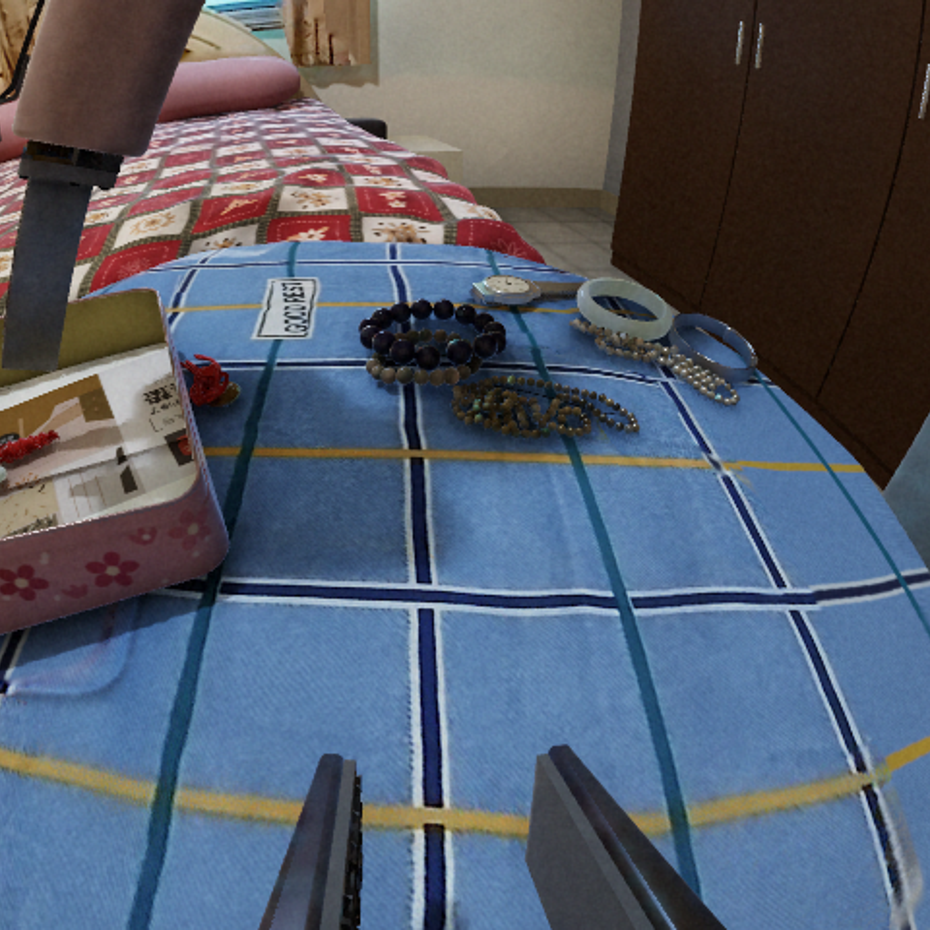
Right now, the pearl necklace near column 675, row 359 is 32cm from the gripper tips.
Relative to the camera, the silver metal bangle near column 746, row 351 sits at a depth of 33cm.
Relative to the jaws and in their own frame, the brown bead necklace near column 489, row 398 is 4cm to the right, 10cm up and 19cm forward.
